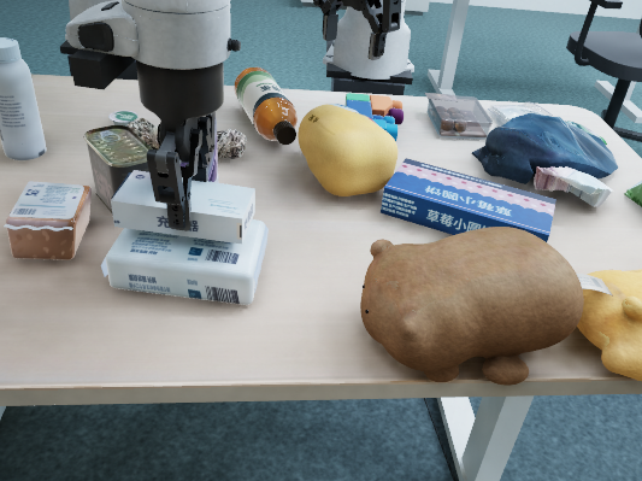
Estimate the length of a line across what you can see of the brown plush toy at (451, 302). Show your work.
Real span ≈ 20.5 cm
Edge pixels: (361, 298), (582, 310)
Span in pixels = √((582 − 361)² + (310 − 298)²) = 221 px
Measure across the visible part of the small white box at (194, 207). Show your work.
Real span ≈ 13.9 cm
Edge pixels: (112, 196), (252, 215)
Span in pixels = √((252 − 112)² + (215 − 196)²) = 141 px
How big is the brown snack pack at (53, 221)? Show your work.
Real span ≈ 8.6 cm
Edge pixels: (6, 218), (87, 224)
Span in pixels = √((87 − 6)² + (224 − 218)²) = 81 px
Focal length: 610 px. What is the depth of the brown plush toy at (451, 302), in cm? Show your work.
Distance = focal length × real span ÷ span in pixels = 610 × 20.5 ÷ 221 = 56.6 cm
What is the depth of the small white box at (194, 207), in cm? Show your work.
Distance = focal length × real span ÷ span in pixels = 610 × 13.9 ÷ 141 = 60.1 cm
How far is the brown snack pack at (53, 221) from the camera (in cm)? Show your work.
Distance = focal length × real span ÷ span in pixels = 610 × 8.6 ÷ 81 = 64.8 cm
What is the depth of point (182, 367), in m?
0.56
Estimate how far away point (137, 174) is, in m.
0.65
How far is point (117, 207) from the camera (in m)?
0.61
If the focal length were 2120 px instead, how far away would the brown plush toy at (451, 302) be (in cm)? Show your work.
Distance = focal length × real span ÷ span in pixels = 2120 × 20.5 ÷ 221 = 196.7 cm
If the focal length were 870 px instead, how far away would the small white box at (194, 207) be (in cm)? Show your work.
Distance = focal length × real span ÷ span in pixels = 870 × 13.9 ÷ 141 = 85.8 cm
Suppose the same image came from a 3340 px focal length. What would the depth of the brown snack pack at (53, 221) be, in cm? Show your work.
Distance = focal length × real span ÷ span in pixels = 3340 × 8.6 ÷ 81 = 354.6 cm
